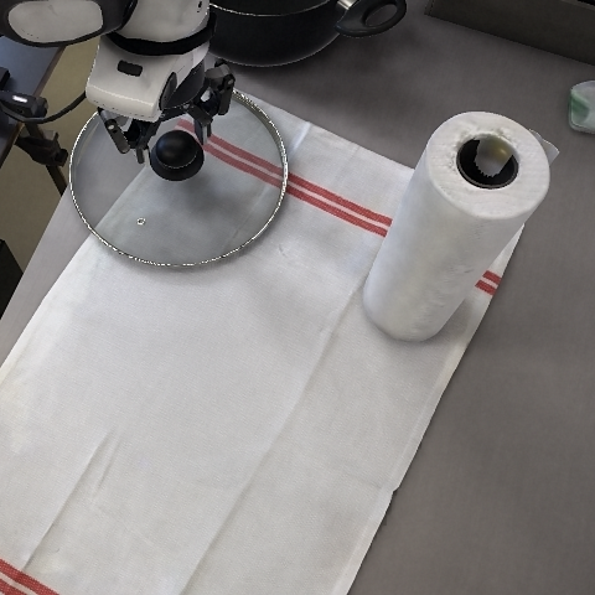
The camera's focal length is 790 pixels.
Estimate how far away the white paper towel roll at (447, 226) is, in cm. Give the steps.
Physical size ~ 8.7 cm
Edges: (400, 203), (499, 252)
Apparent size = sqrt((499 - 400)**2 + (252 - 203)**2) = 110 px
Distance from the camera = focal length * physical size / apparent size = 790 * 8.7 / 110 = 62.5 cm
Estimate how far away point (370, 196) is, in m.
0.890
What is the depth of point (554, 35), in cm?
93.7
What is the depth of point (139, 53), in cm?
63.8
